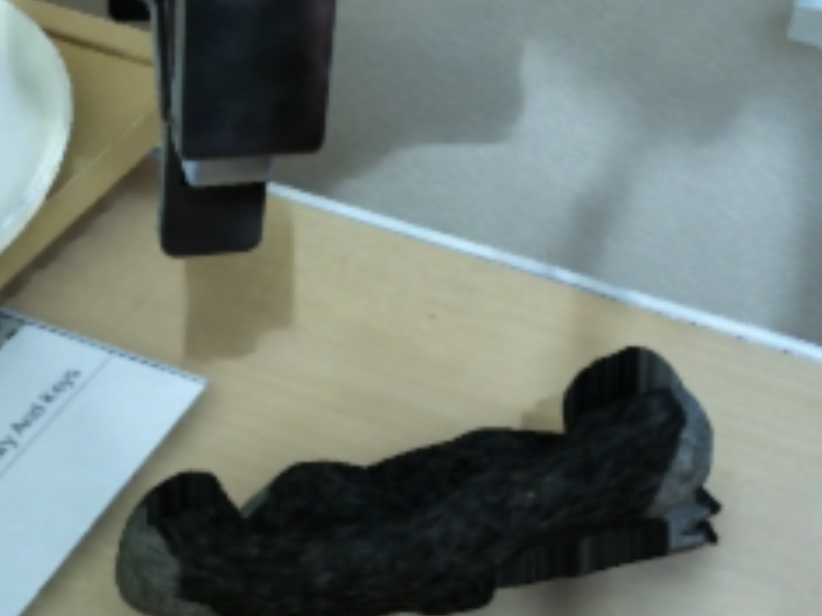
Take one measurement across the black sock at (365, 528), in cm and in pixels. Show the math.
True span ≈ 16.2 cm
Edge pixels: (123, 595), (713, 434)
Span in pixels = √((713 - 123)² + (595 - 434)²) = 612 px
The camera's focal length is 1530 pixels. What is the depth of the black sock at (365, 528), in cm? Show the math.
Depth = focal length · true span / span in pixels = 1530 · 16.2 / 612 = 40.5 cm
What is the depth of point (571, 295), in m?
0.573
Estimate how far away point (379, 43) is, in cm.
70.8
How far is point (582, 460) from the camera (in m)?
0.395
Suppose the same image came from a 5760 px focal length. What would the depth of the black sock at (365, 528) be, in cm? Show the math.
Depth = focal length · true span / span in pixels = 5760 · 16.2 / 612 = 152.5 cm
